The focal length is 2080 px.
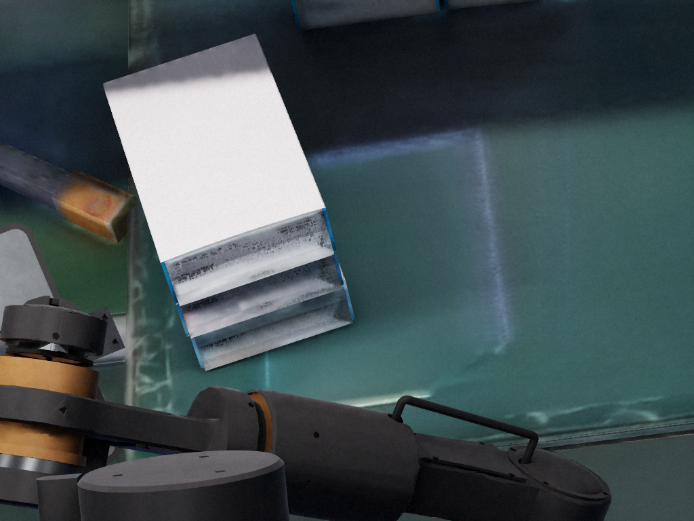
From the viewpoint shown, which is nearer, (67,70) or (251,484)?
(251,484)

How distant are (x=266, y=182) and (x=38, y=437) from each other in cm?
38.9

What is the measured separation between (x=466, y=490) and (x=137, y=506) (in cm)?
33.8

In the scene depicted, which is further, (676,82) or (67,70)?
(67,70)

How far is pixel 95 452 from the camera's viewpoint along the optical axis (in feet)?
3.360

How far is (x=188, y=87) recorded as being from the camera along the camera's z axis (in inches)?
55.46

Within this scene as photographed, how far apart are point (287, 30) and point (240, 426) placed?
2.051ft

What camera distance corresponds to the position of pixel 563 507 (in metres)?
1.127

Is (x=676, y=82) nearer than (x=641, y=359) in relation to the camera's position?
No

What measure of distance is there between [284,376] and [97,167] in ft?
0.861

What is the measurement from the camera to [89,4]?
5.509ft

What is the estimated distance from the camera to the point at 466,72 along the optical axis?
1554 mm

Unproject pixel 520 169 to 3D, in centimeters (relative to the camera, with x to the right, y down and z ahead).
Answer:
(12.4, -6.5, 149.0)

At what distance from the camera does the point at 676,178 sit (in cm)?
146.4

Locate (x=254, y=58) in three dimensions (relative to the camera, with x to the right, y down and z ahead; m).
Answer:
(-0.063, -0.137, 1.417)

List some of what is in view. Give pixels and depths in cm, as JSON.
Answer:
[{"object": "bar", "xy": [77, 190], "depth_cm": 152.5}]

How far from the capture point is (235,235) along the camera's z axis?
4.335ft

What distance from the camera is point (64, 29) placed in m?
1.666
